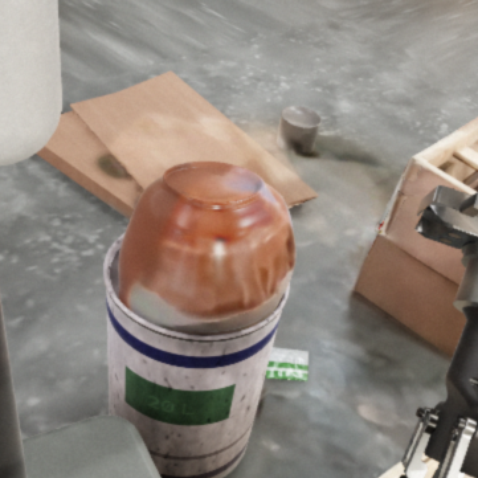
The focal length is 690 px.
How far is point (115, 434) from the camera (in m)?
1.14
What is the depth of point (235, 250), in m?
1.00
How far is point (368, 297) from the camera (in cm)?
188.0
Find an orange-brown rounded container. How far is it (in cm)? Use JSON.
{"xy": [178, 245], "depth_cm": 98.9}
